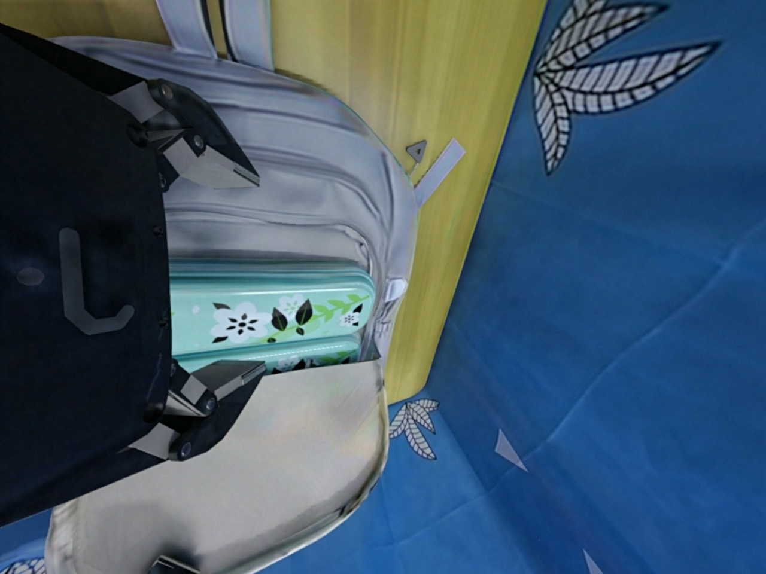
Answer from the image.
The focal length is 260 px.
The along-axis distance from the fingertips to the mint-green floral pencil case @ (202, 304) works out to 2.4 cm.
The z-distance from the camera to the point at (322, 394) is 24.7 cm.
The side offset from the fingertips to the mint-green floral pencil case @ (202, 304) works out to 5.8 cm to the left.
